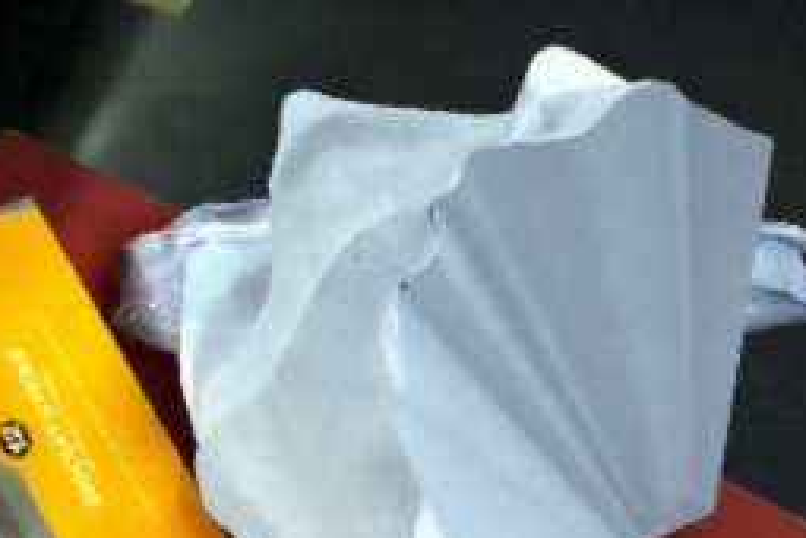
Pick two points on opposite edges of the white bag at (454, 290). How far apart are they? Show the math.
Physical span ≈ 29.7 cm
Opposite edges: (281, 117), (688, 525)
Span in pixels = √((688 - 281)² + (525 - 117)²) = 576 px
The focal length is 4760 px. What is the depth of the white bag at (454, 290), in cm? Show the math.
Depth = focal length · physical span / span in pixels = 4760 · 29.7 / 576 = 245.4 cm
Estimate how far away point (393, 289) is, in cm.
230.5
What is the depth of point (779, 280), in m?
2.437
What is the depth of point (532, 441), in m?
2.383
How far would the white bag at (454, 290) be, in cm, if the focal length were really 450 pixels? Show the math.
Depth = focal length · physical span / span in pixels = 450 · 29.7 / 576 = 23.2 cm
